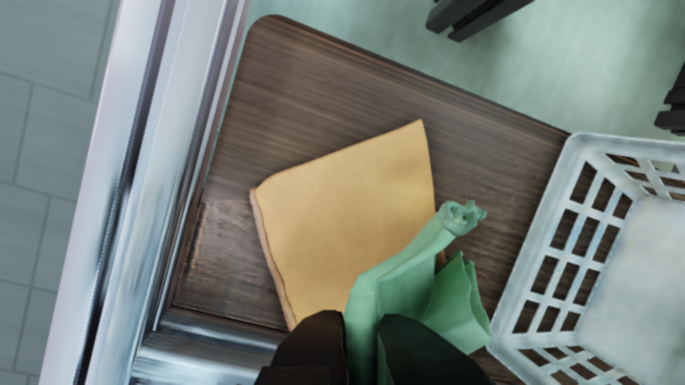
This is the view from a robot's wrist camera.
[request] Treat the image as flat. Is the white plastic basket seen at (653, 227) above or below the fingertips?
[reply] above
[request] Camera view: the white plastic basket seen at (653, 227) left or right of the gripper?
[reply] right
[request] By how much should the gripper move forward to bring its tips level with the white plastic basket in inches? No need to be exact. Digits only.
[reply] 4
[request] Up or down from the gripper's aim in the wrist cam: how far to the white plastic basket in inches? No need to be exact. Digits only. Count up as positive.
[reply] 1
